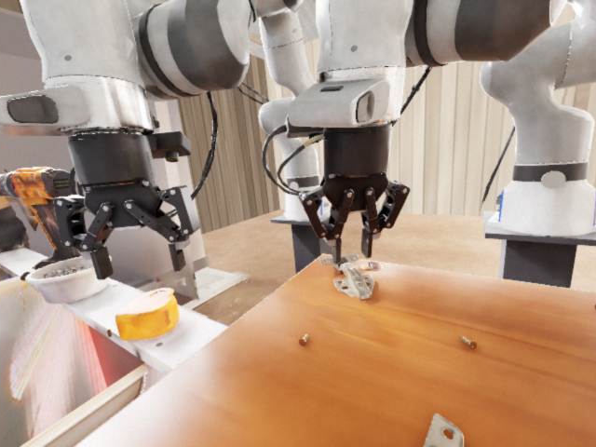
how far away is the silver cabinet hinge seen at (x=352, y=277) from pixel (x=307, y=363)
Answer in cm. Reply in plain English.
My estimate is 14.1 cm.
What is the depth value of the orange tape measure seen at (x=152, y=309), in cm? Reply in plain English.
It's 31.8 cm away.
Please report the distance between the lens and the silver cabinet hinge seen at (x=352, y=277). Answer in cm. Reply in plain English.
Close to 34.8 cm.
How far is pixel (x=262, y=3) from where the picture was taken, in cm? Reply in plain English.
Approximately 55.2 cm.
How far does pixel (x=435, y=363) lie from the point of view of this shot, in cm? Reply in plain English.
Looks like 22.2 cm.
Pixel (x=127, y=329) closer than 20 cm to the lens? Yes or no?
no
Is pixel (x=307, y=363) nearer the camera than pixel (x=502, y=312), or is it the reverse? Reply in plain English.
Pixel (x=307, y=363) is closest.
